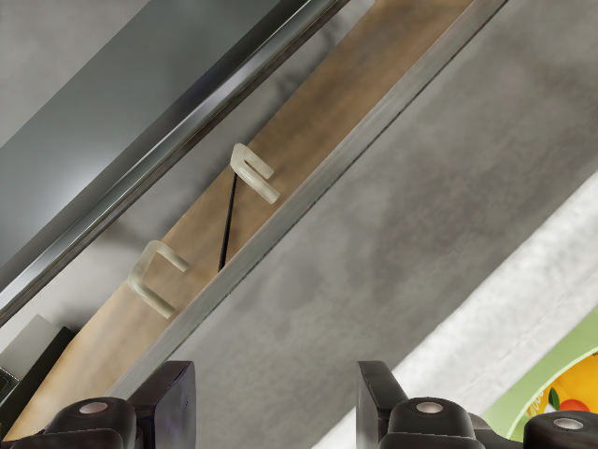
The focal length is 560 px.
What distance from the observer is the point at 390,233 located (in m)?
0.17

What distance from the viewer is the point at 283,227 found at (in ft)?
0.60

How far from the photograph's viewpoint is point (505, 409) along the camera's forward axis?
0.848 feet

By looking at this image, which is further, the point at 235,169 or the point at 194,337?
the point at 235,169

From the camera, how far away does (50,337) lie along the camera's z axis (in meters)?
0.98

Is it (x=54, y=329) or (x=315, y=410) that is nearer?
(x=315, y=410)

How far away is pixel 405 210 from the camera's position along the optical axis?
6.80 inches

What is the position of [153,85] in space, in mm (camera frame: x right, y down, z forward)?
(-50, -48, 193)

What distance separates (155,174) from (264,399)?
87 mm

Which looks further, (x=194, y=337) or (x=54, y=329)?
(x=54, y=329)

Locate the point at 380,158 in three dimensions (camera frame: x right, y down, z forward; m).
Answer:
(0.024, -0.020, 0.168)

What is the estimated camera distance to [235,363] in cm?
18.1

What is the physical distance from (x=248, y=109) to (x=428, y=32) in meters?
0.66

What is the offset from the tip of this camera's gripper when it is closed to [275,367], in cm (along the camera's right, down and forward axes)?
(-0.2, 0.5, 5.1)

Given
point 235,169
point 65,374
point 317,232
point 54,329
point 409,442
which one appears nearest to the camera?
point 409,442

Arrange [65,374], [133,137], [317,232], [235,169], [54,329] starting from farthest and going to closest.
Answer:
[54,329], [65,374], [235,169], [133,137], [317,232]

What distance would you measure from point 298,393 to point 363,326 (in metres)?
0.03

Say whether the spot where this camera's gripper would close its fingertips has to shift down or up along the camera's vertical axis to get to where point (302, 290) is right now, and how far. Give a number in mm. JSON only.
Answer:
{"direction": "up", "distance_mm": 21}

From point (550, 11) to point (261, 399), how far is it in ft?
0.48

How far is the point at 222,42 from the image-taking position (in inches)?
7.55

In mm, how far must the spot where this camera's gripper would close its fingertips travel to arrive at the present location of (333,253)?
56

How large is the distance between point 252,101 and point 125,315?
1.671ft

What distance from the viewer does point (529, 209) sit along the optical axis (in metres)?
0.18

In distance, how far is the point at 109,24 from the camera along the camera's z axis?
0.19 metres

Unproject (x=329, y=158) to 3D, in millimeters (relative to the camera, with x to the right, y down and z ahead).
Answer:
(11, -24, 202)

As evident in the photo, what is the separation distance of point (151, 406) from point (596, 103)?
0.15m

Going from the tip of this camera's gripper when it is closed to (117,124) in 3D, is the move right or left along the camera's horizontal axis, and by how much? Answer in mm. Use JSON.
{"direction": "left", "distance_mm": 58}
